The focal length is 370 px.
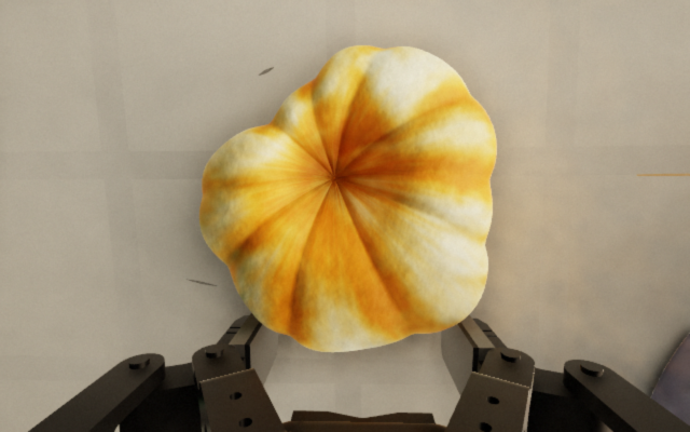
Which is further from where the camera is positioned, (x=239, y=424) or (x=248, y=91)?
(x=248, y=91)

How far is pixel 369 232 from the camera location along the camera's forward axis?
0.111 meters

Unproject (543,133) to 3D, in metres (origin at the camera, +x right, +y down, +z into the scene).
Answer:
(0.079, -0.033, 0.146)

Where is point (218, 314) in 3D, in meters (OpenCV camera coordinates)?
(-0.054, 0.042, 0.157)

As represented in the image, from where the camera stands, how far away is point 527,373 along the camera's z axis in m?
0.094

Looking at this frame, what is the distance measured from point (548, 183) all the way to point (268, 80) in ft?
0.391

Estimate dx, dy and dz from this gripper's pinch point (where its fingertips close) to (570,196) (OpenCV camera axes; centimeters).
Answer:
(8.5, -5.3, 0.0)

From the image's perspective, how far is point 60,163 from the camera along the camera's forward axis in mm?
152

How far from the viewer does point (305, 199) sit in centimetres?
11.7

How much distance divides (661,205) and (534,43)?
83 mm

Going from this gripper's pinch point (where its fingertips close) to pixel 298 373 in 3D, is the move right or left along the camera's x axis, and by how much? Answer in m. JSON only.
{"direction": "left", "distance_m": 0.026}

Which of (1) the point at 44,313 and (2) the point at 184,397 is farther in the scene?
(1) the point at 44,313

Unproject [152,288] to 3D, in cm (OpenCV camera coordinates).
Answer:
(-8.2, 3.1, 15.7)

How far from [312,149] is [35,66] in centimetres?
12.5

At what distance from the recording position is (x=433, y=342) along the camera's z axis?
15.6 cm

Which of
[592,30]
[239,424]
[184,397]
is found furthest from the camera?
[592,30]

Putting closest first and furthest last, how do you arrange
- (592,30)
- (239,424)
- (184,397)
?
(239,424)
(184,397)
(592,30)

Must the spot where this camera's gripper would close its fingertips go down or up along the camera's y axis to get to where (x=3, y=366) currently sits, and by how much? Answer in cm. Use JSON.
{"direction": "down", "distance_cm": 2.2}

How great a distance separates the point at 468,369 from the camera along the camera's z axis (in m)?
0.113

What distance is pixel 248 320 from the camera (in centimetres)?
12.8

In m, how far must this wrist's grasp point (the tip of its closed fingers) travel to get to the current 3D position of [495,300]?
0.058

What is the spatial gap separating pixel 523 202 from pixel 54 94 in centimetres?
19.5

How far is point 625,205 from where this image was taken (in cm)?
14.8

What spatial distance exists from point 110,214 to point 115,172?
18mm

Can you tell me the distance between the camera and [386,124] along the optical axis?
0.108 m

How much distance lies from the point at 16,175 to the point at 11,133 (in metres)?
0.017

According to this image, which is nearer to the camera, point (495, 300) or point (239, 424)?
point (239, 424)
